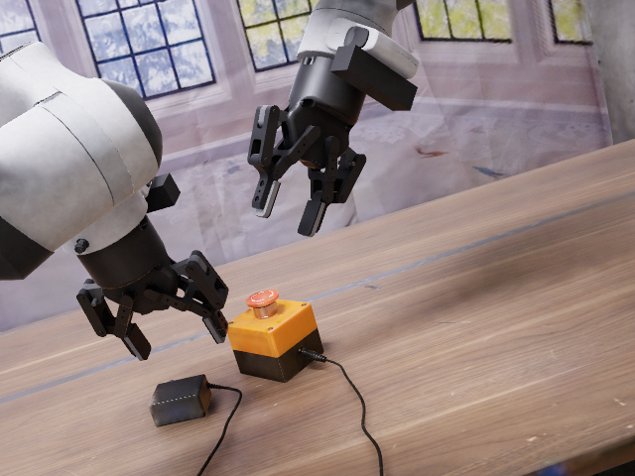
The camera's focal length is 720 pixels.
**Estimate the distance between the camera and the black block at pixel (178, 406).**
It's about 30.1 inches away.

**Is pixel (227, 159) further away from the camera than pixel (299, 446)?**
yes

**How far does the black block at pixel (178, 406) sit from pixel (386, 92)?**
About 15.3 inches.

**How long would a straight line from pixel (227, 159) to pixel (445, 286) be?**
They're about 17.5 inches apart.

